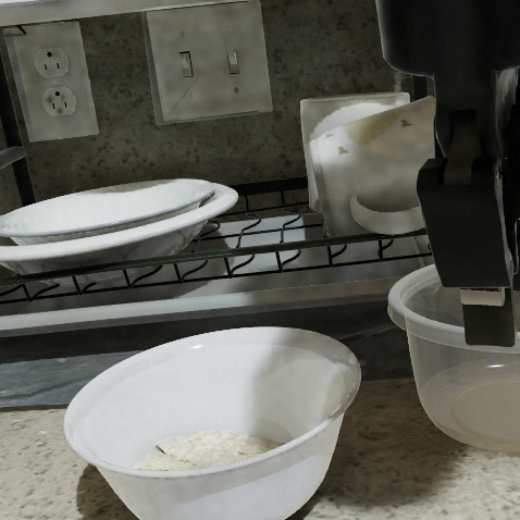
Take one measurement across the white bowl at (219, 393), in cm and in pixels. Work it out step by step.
True size ≈ 13.4 cm
Opposite edges: (63, 423), (341, 423)
Size in pixels = 341 − 63 = 278 px
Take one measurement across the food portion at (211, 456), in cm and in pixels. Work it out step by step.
True size ≈ 2.6 cm
Opposite edges: (188, 460), (235, 452)
Size in pixels = √((235 − 188)² + (460 − 452)²) = 48 px
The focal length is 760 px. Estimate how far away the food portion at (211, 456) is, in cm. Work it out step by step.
Depth = focal length × true size ÷ size in pixels = 760 × 2.6 ÷ 48 = 41.2 cm
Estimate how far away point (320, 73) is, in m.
0.779
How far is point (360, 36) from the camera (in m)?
0.768
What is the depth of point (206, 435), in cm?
43.0
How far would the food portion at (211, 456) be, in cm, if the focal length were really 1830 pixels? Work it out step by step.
Depth = focal length × true size ÷ size in pixels = 1830 × 2.6 ÷ 48 = 99.1 cm
